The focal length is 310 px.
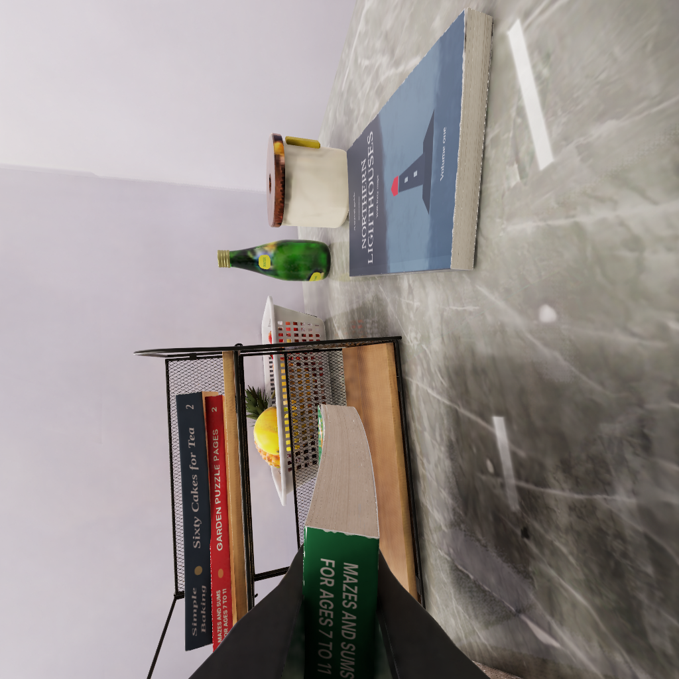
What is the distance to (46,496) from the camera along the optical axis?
588 millimetres

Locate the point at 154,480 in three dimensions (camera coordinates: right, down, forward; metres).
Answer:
(-0.380, 0.290, 0.642)

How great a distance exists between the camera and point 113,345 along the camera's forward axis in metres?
0.661

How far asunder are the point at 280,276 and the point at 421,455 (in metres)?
0.359

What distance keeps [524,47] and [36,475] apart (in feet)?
2.930

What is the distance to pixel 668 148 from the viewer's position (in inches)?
4.52

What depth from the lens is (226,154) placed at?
0.676m

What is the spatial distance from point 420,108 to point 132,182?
2.490 feet

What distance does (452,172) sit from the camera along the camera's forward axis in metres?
0.199

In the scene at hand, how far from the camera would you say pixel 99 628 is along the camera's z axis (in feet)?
1.896

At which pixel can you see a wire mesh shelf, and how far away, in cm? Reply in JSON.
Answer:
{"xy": [362, 382], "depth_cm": 38.1}

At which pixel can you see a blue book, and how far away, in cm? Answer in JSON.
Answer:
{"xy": [401, 229], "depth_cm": 26.5}

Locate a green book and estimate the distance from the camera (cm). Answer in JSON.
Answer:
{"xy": [341, 576], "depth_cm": 8.8}

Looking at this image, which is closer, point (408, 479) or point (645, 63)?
point (645, 63)

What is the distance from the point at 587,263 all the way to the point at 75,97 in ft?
2.520

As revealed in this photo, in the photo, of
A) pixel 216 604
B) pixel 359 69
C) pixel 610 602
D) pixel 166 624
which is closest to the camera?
pixel 610 602

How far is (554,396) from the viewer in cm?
16.2

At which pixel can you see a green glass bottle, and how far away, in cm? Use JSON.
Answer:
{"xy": [291, 264], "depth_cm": 50.5}

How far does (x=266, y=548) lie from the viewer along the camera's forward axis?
2.215 ft

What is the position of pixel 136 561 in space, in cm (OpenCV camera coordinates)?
(-39.7, 43.5, 61.0)

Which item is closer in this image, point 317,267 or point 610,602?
point 610,602
